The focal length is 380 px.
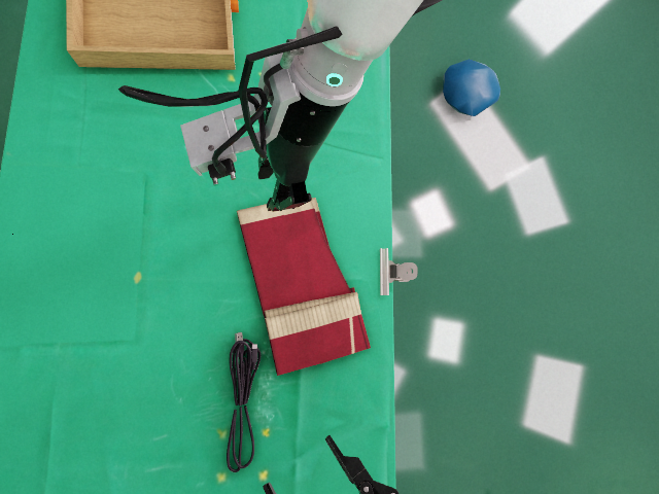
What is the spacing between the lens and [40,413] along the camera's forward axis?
1.655 ft

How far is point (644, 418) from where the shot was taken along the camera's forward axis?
1448 millimetres

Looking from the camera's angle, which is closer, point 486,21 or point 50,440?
point 50,440

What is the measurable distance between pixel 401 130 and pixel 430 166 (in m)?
0.180

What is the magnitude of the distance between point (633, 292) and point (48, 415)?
1.906 m

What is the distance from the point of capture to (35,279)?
0.527 metres

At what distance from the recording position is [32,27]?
1.899 ft

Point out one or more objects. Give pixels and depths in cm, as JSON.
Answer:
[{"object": "black data cable", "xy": [243, 381], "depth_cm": 54.2}]

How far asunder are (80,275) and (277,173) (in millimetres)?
343

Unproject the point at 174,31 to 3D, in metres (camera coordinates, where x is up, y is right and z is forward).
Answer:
(0.352, -0.253, 0.614)

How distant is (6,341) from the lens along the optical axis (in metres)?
0.510

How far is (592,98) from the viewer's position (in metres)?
1.640

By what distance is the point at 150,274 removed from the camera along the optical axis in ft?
1.824

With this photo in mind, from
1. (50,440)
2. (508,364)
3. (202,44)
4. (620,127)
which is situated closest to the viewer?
(50,440)

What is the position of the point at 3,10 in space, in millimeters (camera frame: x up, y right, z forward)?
(780, -1076, 1244)

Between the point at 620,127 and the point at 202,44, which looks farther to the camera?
the point at 620,127

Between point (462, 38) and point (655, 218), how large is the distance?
1.118 metres

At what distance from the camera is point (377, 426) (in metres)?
0.582
